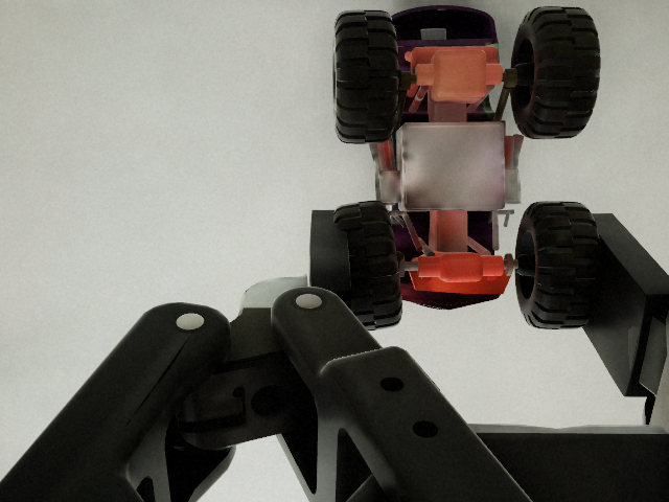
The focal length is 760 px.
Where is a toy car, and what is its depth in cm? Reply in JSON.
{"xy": [409, 255], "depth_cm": 18.6}
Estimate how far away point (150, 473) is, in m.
0.097
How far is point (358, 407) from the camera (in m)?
0.090
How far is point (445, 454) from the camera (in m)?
0.082
